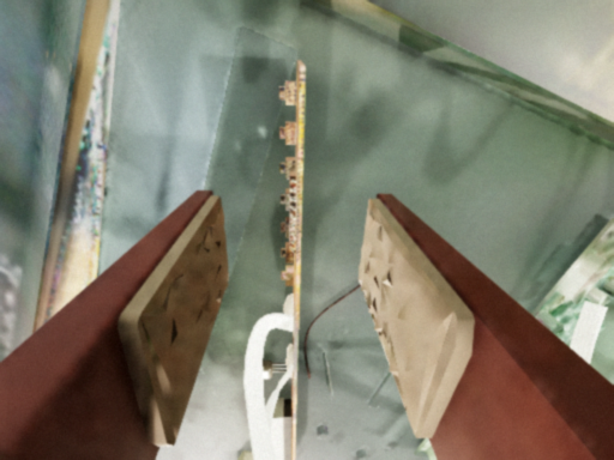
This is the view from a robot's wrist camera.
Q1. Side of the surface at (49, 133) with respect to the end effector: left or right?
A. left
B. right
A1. A

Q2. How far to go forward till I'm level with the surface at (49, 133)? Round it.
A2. 0.03 m.

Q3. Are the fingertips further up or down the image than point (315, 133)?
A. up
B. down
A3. B

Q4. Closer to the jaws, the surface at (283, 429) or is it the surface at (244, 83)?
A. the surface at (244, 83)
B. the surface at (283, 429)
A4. A

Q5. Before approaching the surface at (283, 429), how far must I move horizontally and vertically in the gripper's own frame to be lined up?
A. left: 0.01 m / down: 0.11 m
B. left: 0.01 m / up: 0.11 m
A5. A

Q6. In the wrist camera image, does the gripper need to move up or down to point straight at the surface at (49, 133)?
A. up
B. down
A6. A

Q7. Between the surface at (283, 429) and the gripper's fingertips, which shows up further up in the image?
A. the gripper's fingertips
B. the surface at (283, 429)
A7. A

